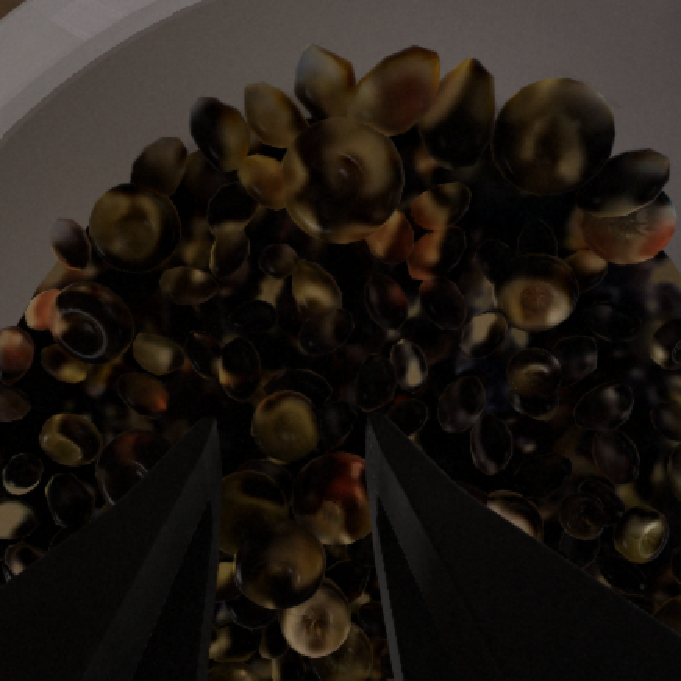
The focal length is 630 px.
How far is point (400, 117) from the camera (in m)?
0.107
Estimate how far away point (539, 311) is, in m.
0.127
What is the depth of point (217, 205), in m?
0.121
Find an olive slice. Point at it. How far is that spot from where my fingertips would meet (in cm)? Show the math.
Where the fingertips would meet: at (292, 442), depth ≈ 11.6 cm
Olive slice: at (331, 492), depth ≈ 12.0 cm
Forward = object depth - fingertip depth = 12.0 - 11.6 = 0.4 cm
Right of the fingertips ≈ 0.8 cm
Down from the fingertips ≈ 1.1 cm
Distance = sqrt(forward^2 + right^2 + down^2) = sqrt(0.4^2 + 0.8^2 + 1.1^2) = 1.4 cm
